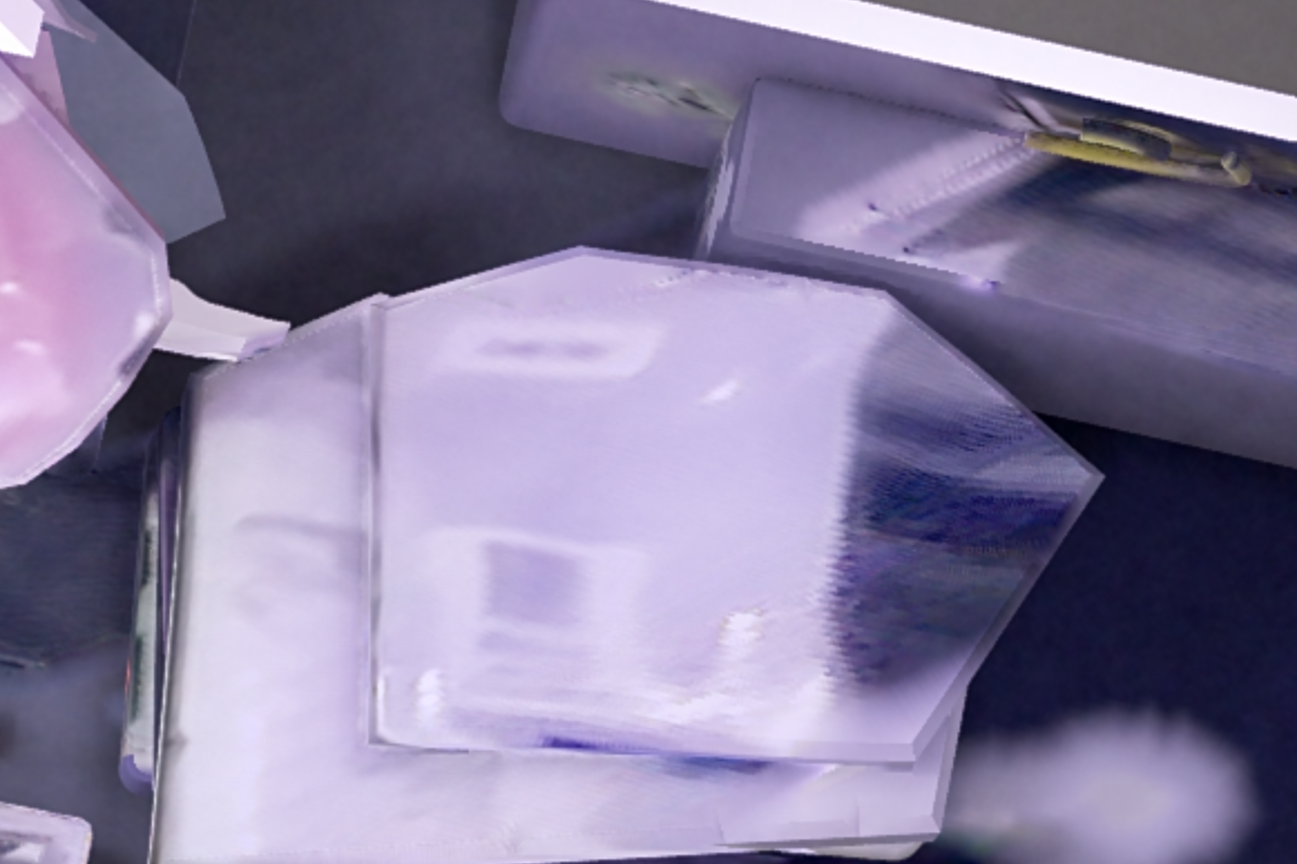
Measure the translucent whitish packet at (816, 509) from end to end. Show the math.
Real size: about 15.3 cm
Edge pixels: (368, 492), (1075, 519)
Apparent size = sqrt((1075 - 368)^2 + (519 - 492)^2) = 708 px
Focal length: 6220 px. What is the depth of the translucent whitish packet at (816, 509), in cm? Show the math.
Depth = focal length * real size / apparent size = 6220 * 15.3 / 708 = 134.4 cm
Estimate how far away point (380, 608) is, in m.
1.311
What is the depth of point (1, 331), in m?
1.243
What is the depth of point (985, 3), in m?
0.917
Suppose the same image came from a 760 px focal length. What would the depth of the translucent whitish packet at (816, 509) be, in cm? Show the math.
Depth = focal length * real size / apparent size = 760 * 15.3 / 708 = 16.4 cm
